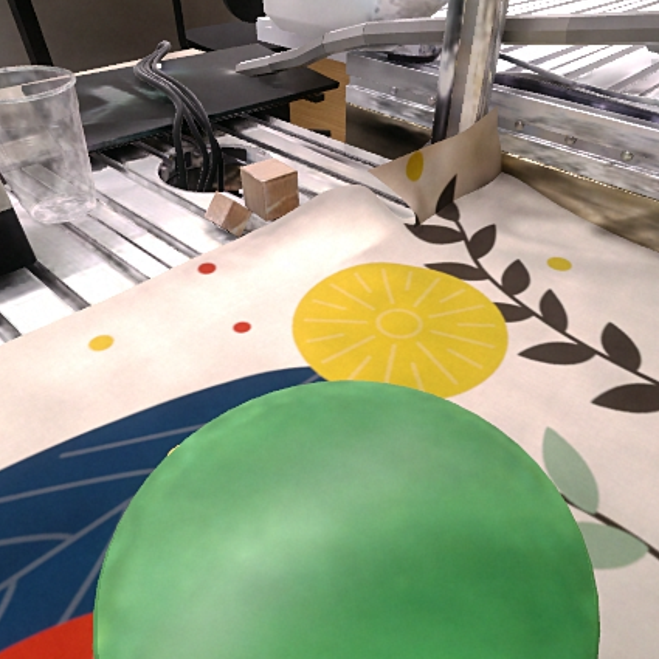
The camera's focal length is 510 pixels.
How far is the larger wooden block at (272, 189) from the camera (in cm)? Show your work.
Real span ~ 4.2 cm
Opposite edges: (243, 193), (297, 186)
Span in pixels = sqrt((297 - 243)**2 + (193 - 186)**2) = 54 px
Depth = focal length * real span / span in pixels = 510 * 4.2 / 54 = 39.7 cm
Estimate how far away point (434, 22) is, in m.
0.367
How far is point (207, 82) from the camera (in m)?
0.555
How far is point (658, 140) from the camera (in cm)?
32.0
